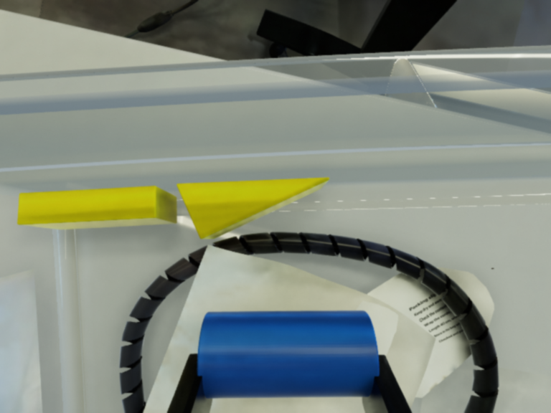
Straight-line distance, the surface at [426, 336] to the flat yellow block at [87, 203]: 0.171 metres.
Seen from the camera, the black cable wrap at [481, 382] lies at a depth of 0.165 metres.
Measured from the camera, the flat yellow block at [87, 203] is 0.148 metres away.
